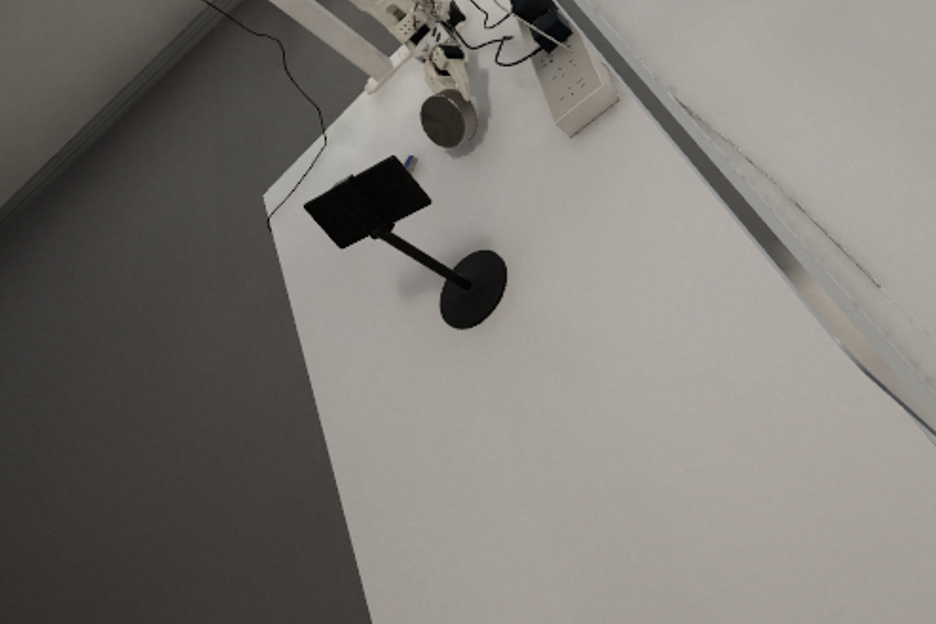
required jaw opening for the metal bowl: 8 cm
